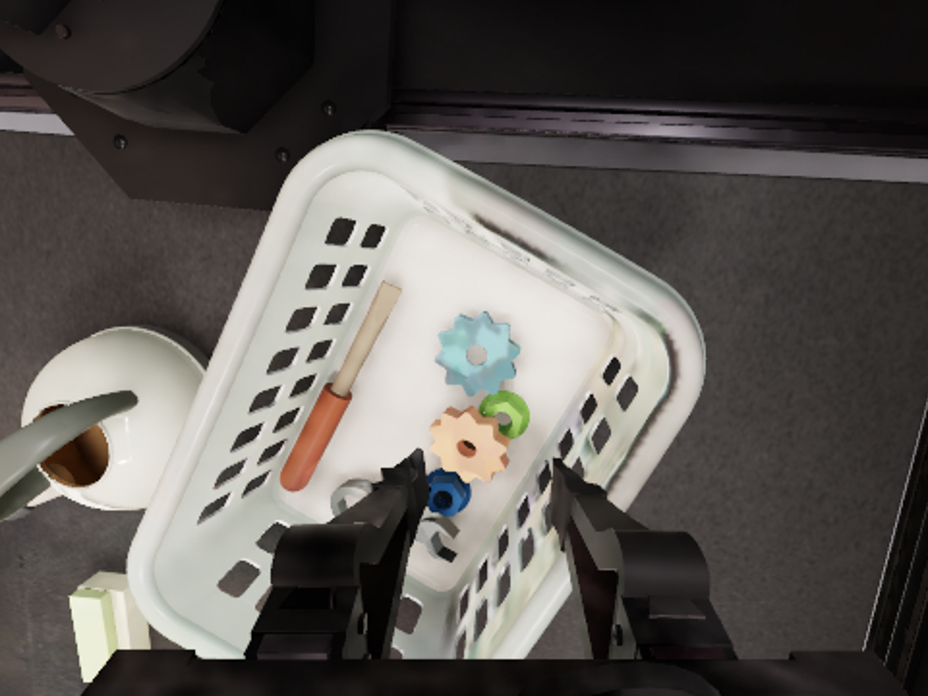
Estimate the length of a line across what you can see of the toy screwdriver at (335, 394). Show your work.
True span ≈ 15.3 cm
Edge pixels: (288, 490), (391, 284)
Apparent span = √((391 − 288)² + (490 − 284)²) = 230 px
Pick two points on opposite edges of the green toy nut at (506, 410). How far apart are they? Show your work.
True span ≈ 3.2 cm
Edge pixels: (490, 394), (525, 430)
Apparent span = √((525 − 490)² + (430 − 394)²) = 50 px
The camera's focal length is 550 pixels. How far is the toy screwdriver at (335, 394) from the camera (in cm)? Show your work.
Distance from the camera = focal length × true span / apparent span = 550 × 15.3 / 230 = 36.6 cm
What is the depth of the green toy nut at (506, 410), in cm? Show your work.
Distance from the camera = focal length × true span / apparent span = 550 × 3.2 / 50 = 35.2 cm
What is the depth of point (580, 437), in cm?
29.6
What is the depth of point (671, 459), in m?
0.344
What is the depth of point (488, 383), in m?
0.336
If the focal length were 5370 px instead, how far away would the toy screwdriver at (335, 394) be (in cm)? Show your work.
Distance from the camera = focal length × true span / apparent span = 5370 × 15.3 / 230 = 357.2 cm
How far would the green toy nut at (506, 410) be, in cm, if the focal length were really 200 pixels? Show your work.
Distance from the camera = focal length × true span / apparent span = 200 × 3.2 / 50 = 12.8 cm
